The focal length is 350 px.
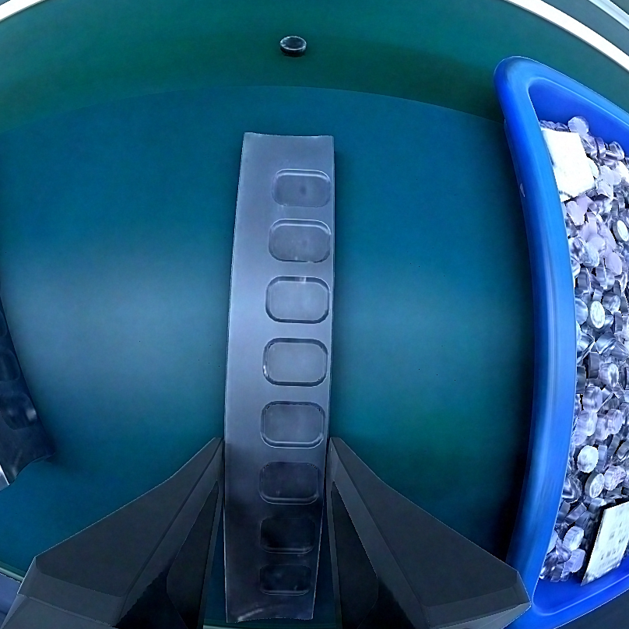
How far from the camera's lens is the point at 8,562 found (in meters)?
0.090

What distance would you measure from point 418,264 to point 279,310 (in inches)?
2.21

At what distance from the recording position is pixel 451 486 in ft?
0.386

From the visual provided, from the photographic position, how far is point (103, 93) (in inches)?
4.96

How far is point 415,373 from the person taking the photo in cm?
12.2

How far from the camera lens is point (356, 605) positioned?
0.227 feet

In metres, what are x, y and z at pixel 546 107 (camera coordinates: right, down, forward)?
(0.122, -0.109, 0.131)

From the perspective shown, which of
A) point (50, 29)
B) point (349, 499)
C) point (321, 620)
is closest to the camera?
point (349, 499)

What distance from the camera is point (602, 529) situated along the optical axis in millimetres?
97

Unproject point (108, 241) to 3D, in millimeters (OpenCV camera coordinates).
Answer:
(-79, -30, 117)

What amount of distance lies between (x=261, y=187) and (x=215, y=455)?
0.088m

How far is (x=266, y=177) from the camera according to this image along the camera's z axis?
11.5 cm

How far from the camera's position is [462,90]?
0.472ft

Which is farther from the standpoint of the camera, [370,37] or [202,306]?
[370,37]

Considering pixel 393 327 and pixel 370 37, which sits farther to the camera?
pixel 370 37

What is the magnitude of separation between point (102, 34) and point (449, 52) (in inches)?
7.88

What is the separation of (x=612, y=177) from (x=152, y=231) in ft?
0.752
